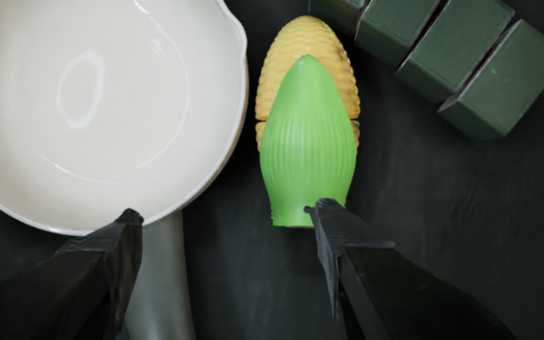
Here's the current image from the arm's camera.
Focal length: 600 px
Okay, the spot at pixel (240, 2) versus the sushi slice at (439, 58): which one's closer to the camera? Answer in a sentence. The closer one is the sushi slice at (439, 58).
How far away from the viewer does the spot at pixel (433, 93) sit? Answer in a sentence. I'd say 9.0 inches.
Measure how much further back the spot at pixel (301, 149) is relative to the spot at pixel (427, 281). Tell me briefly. Around 3.6 inches, I think.
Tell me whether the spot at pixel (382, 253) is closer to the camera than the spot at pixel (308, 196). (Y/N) Y
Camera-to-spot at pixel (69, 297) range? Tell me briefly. Maybe 4.4 inches.
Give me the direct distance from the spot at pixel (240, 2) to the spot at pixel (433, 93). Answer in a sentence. I get 3.5 inches.
